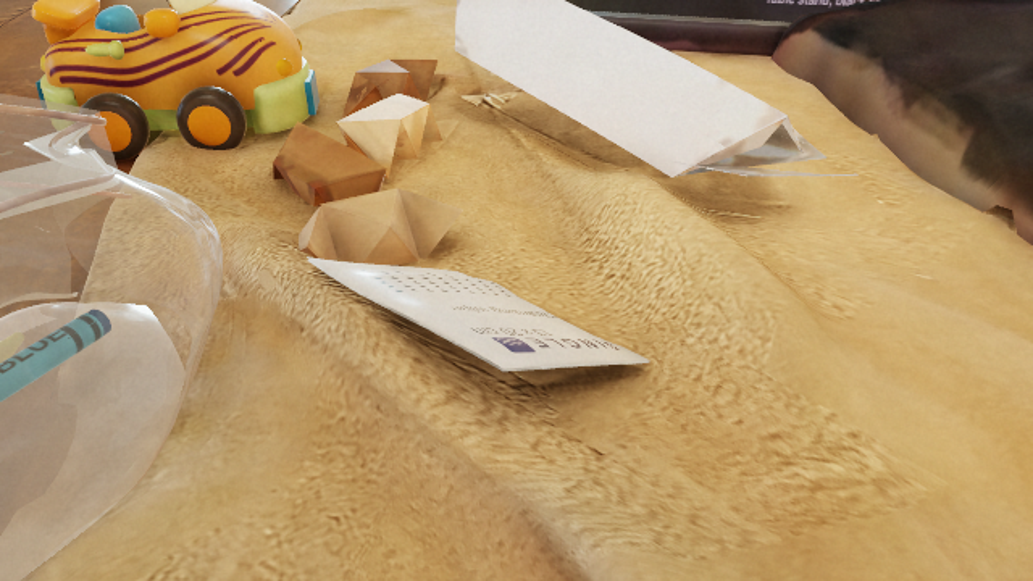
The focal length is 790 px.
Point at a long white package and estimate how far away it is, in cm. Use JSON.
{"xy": [559, 42], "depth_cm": 33.7}
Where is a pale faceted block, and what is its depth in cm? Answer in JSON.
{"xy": [407, 118], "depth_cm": 34.5}
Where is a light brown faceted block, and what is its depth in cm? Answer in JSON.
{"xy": [373, 225], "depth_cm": 25.9}
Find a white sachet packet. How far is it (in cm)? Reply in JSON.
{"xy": [476, 321], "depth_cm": 20.7}
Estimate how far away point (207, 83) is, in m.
0.361
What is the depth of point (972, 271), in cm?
29.1
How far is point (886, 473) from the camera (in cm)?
18.6
